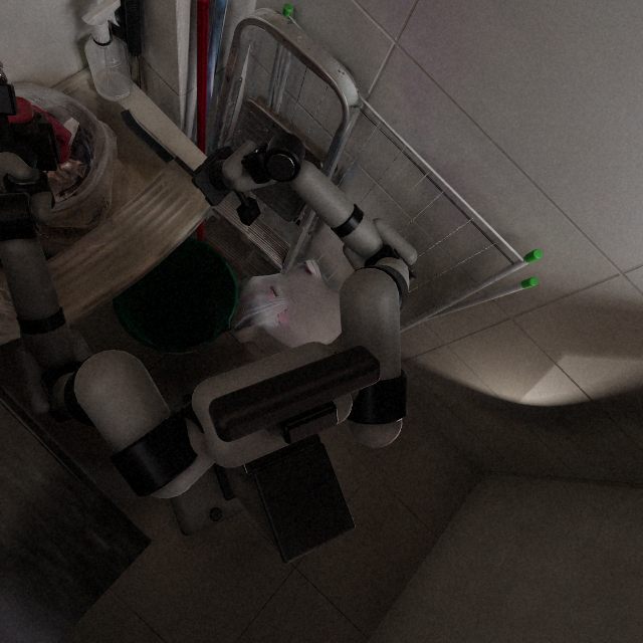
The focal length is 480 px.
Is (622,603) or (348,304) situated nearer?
(348,304)

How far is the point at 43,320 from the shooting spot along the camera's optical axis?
725 mm

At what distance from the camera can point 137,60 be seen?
1.051m

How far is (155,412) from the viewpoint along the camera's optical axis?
57.6 centimetres

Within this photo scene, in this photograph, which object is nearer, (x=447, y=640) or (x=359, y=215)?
(x=359, y=215)

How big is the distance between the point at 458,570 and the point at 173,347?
1309 millimetres

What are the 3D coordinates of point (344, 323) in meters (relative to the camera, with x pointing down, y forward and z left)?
(0.002, 0.661, -0.031)

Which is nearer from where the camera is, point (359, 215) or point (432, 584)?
point (359, 215)

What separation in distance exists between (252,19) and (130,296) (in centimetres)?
104.0

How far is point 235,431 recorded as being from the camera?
45.1 centimetres

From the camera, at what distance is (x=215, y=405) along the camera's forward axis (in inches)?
18.12

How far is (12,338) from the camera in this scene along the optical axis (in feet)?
2.783

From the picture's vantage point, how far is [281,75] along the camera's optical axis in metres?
1.068

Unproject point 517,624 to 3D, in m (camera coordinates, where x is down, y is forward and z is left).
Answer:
(0.817, 1.298, -0.530)

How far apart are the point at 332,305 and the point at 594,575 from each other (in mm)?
1055

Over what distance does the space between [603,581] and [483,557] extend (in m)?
0.480

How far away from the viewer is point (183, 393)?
5.384ft

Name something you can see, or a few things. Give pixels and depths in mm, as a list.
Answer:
- black handle (136, 9): 948 mm
- metal step ladder (275, 23): 911 mm
- clear spray bottle (110, 84): 1023 mm
- red broom handle (202, 135): 1208 mm
- drying rack (510, 267): 1018 mm
